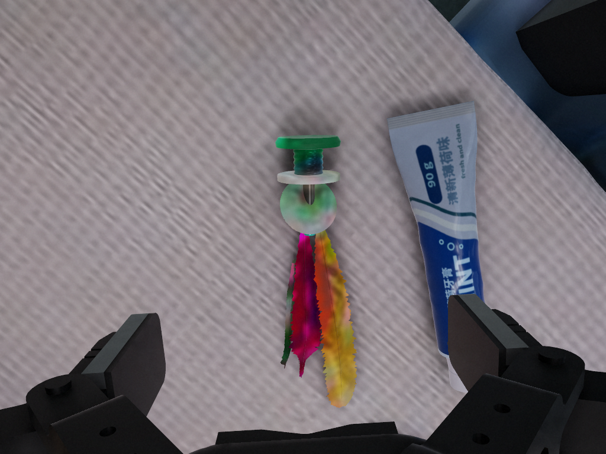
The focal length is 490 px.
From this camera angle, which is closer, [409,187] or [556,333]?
[409,187]

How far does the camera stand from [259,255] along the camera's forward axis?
34.3 centimetres

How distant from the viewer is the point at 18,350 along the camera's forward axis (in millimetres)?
357

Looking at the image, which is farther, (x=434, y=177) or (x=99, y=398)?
(x=434, y=177)

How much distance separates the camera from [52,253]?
34.2cm

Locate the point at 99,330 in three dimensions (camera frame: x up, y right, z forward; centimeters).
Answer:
(-7.5, -14.7, 35.4)

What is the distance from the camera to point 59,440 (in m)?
0.077

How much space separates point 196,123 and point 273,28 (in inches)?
3.08

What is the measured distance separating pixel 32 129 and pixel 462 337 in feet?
1.005

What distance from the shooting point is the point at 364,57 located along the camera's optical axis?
0.315 m

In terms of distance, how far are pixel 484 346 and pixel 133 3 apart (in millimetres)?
295

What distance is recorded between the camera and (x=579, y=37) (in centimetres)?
59.0

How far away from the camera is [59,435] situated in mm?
76

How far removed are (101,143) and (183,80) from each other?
0.227 feet

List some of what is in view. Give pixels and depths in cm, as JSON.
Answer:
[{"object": "feather shuttlecock", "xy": [316, 210], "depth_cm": 31.1}, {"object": "toothpaste tube", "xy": [437, 181], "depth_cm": 30.7}]

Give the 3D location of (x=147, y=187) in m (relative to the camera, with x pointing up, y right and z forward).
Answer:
(0.027, -0.106, 0.332)

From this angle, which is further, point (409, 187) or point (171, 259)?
point (171, 259)

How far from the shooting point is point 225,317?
0.353 metres
